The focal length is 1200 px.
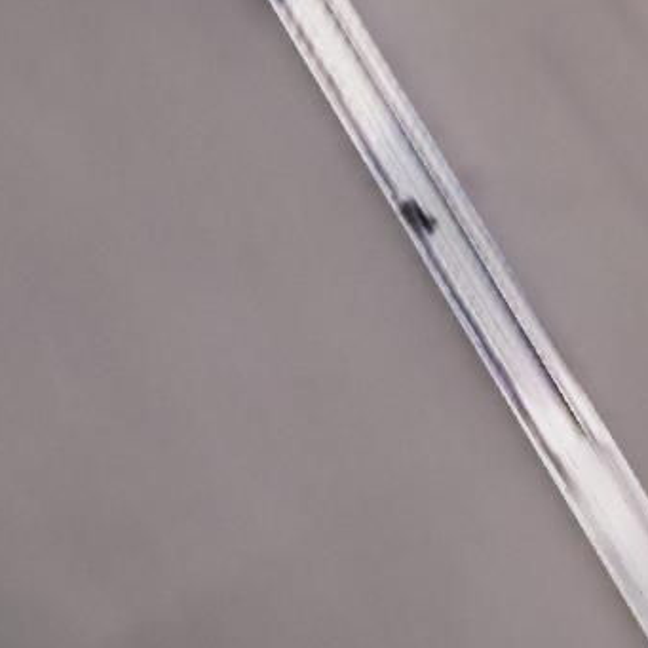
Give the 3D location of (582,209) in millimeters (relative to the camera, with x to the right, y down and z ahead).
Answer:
(256, -112, 1214)

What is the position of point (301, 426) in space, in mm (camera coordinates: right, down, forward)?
(-23, 101, 1171)

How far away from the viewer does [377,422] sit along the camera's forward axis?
46.28 inches

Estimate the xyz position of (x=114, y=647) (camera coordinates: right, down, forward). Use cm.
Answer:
(-20.1, 31.1, 113.4)

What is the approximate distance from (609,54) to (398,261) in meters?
0.30

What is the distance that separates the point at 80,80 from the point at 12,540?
0.46 metres

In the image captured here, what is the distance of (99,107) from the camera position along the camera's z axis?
1.20 meters

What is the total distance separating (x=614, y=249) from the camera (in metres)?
1.21

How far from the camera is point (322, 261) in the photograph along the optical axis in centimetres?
119.4

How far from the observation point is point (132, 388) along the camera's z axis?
1.17m

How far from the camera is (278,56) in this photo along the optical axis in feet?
4.00

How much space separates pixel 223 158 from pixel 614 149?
1.282 ft

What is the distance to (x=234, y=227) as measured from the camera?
3.917 feet

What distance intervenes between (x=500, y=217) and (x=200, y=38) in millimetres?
350

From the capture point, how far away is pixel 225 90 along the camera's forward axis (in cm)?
121.2

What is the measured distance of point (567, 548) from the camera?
116.9cm
